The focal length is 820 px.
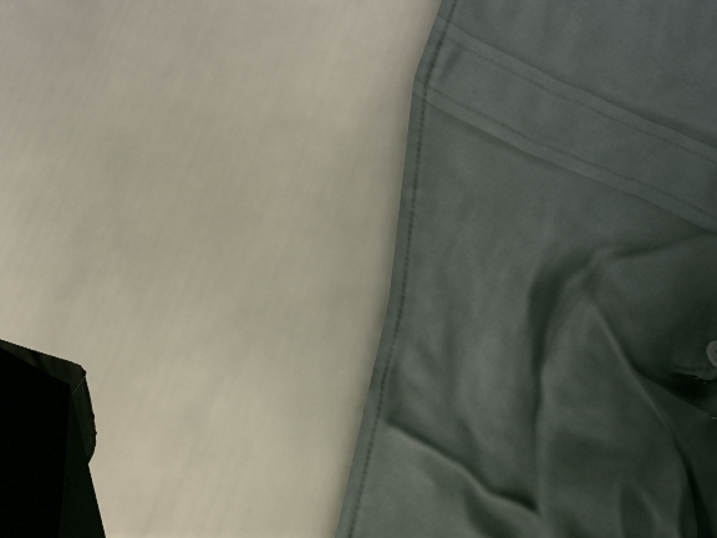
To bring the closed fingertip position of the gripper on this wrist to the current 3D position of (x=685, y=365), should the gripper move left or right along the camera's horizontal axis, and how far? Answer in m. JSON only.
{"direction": "right", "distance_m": 0.104}

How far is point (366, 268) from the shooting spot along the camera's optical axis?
0.292 meters

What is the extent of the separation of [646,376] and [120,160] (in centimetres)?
19.9

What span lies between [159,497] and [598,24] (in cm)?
23.3

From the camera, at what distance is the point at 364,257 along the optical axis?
0.293 metres

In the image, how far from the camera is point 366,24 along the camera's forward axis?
307 millimetres

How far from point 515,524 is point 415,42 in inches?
6.94

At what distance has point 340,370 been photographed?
28.6 centimetres

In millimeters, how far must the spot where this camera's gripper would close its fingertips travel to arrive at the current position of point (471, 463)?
173

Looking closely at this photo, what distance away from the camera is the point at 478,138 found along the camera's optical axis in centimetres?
29.8

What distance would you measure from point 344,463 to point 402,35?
158 mm

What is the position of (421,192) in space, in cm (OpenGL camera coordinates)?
(2.3, 2.7, -29.2)

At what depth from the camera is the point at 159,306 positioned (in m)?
0.288

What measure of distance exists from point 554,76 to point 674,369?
11.5cm

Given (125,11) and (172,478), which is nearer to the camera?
(172,478)

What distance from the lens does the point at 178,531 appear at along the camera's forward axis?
0.276 metres

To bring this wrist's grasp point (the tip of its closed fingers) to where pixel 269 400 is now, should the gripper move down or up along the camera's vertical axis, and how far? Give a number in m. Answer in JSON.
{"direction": "down", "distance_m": 0.034}

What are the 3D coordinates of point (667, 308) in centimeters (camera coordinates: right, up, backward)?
(10.6, -1.3, -27.7)

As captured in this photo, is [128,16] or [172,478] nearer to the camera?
[172,478]

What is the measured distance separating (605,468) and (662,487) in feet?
0.066

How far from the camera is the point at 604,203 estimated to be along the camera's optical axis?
11.39 inches

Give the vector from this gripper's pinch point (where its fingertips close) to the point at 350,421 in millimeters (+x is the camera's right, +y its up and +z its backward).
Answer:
(-9, -42, -174)

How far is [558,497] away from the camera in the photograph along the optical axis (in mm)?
266

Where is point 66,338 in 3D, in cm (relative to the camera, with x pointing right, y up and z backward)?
(-10.0, -2.4, -28.5)
